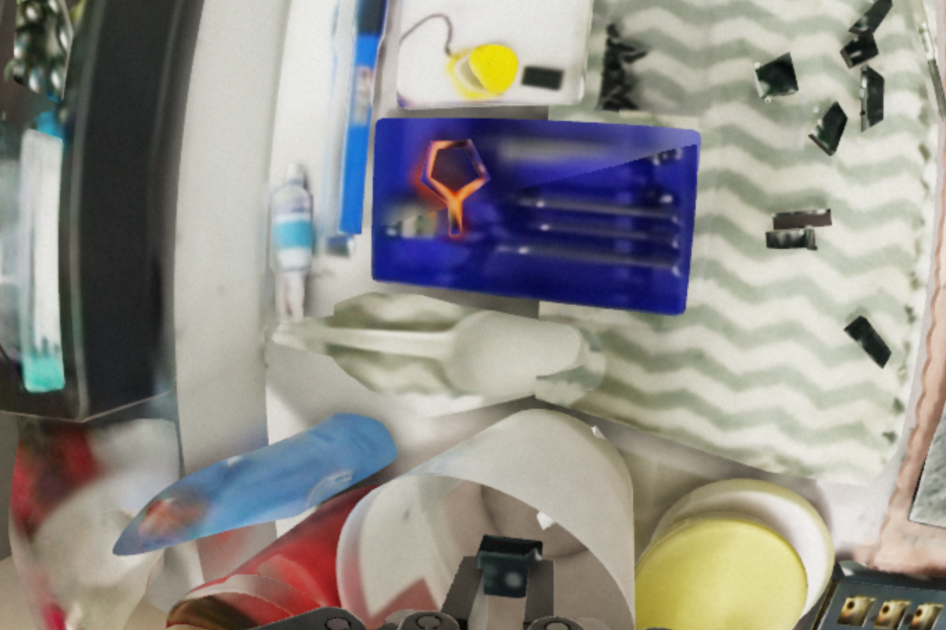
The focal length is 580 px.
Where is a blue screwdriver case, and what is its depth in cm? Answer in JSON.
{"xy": [484, 237], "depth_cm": 21.8}
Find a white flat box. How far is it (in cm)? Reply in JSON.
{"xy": [452, 21], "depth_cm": 21.1}
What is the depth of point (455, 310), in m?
0.229
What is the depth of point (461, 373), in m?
0.228
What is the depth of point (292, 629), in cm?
9.0
